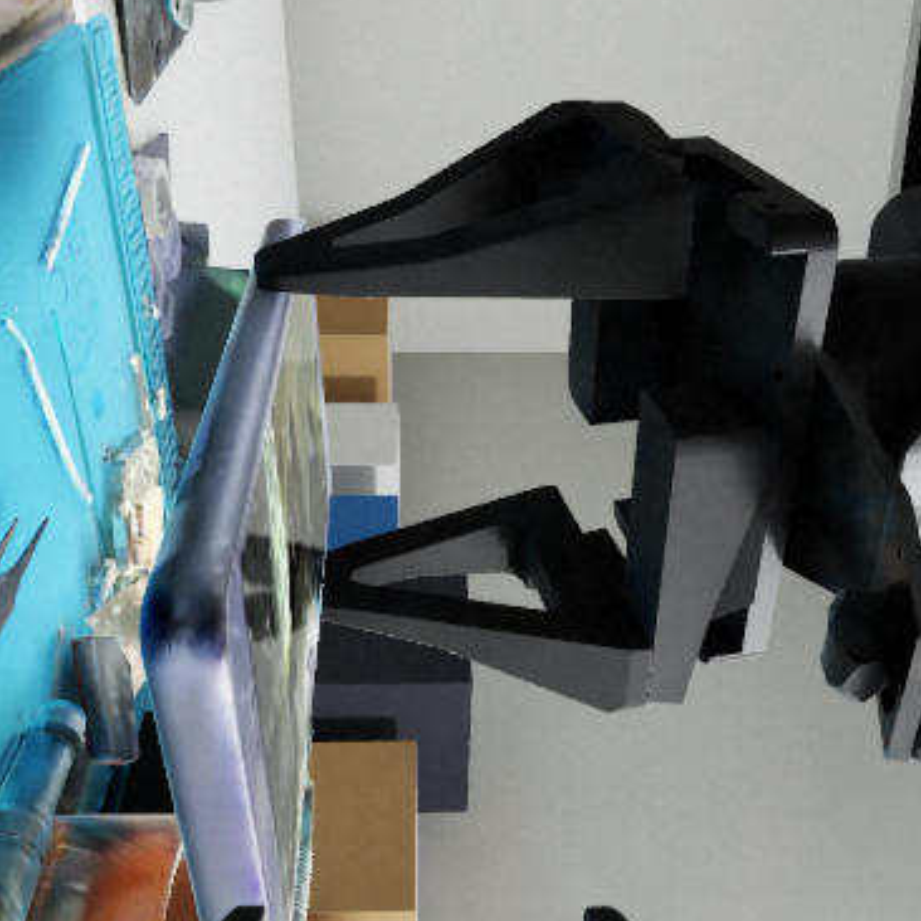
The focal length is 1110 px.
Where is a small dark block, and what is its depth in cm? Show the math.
Pixel: (122, 738)
Edge pixels: (97, 634), (117, 764)
Apparent size = sqrt((117 - 97)^2 + (764 - 634)^2) = 132 px
Real size ≈ 3.7 cm
Depth = focal length * real size / apparent size = 1110 * 3.7 / 132 = 31.1 cm
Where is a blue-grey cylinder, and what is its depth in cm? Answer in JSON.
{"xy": [51, 751], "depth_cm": 27.0}
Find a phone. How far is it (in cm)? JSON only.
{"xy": [240, 481], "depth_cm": 14.7}
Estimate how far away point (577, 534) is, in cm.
27.0
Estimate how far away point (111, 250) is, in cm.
35.6
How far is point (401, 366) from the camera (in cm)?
132.1
